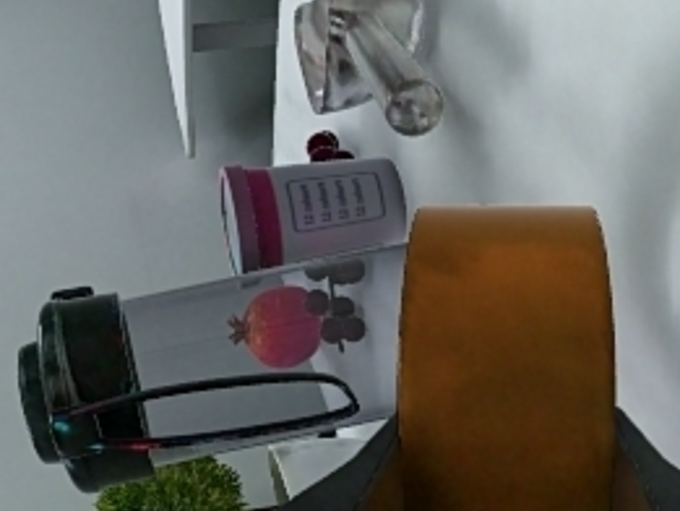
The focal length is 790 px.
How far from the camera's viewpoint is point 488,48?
32.3cm

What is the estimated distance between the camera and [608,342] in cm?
14.1

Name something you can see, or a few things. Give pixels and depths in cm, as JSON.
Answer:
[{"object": "orange tape roll", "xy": [467, 444], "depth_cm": 14.2}, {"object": "clear container", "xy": [287, 340], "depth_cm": 30.4}]

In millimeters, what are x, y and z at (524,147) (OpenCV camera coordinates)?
(72, -43, 305)

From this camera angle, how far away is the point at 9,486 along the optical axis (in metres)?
1.429

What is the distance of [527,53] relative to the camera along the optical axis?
292mm

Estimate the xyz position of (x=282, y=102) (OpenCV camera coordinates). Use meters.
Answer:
(-0.057, -0.145, 0.754)

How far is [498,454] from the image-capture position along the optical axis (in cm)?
14.1

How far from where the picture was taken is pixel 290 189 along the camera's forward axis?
43.7 cm

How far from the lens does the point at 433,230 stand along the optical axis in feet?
0.547

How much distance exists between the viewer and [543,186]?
296mm
